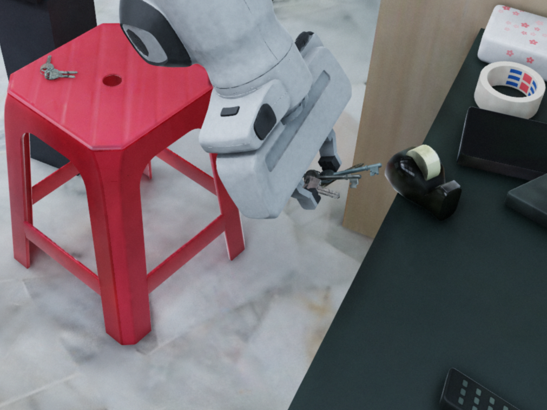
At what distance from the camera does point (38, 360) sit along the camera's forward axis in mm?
1507

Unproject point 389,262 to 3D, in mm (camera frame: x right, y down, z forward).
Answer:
(138, 68, 964)

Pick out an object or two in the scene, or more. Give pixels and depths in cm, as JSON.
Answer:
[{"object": "white tape roll", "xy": [524, 78], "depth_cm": 118.1}, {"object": "black box", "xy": [523, 136], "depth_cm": 109.7}, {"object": "red plastic stool", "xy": [86, 125], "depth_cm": 129.3}, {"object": "black tape dispenser", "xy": [408, 164], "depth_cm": 100.5}, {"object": "keys", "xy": [327, 178], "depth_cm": 85.6}, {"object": "white tissue box", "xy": [534, 36], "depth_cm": 121.4}]

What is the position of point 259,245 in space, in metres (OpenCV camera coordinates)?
(-0.030, 0.087, 1.724)

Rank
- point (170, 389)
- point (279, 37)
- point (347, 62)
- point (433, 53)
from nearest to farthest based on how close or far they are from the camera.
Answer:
1. point (279, 37)
2. point (433, 53)
3. point (170, 389)
4. point (347, 62)

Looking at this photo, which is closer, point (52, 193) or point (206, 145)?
point (206, 145)

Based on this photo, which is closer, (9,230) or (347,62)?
(9,230)

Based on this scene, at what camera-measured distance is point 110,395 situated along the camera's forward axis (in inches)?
57.70

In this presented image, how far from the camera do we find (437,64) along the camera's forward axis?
1.40m

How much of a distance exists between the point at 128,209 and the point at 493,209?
0.60 meters

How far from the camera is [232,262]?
1.69m

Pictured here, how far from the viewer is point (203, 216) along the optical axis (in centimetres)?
177.3

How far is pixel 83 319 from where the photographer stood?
157.4 cm

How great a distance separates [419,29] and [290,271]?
574 mm

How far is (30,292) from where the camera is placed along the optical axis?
1611 mm

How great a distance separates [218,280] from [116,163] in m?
0.46

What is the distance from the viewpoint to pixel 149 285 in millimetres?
1487

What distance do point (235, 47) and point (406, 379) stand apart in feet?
1.28
